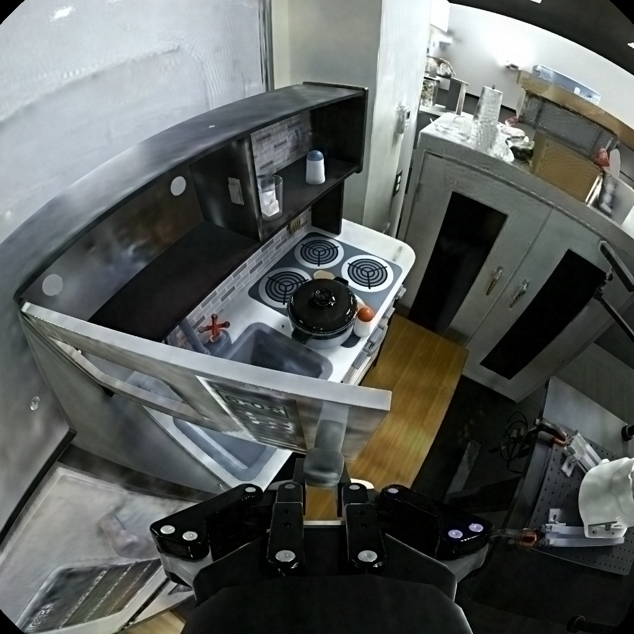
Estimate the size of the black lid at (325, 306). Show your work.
True span ≈ 12.0 cm
Endpoints: (288, 306), (357, 306)
Apparent span = 357 − 288 = 69 px
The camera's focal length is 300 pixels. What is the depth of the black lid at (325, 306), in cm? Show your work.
Depth = focal length × true span ÷ apparent span = 300 × 12.0 ÷ 69 = 52.2 cm
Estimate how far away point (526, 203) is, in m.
0.688
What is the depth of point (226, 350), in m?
0.533
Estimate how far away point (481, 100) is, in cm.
59.3
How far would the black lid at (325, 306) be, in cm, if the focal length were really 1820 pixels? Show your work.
Depth = focal length × true span ÷ apparent span = 1820 × 12.0 ÷ 69 = 316.5 cm
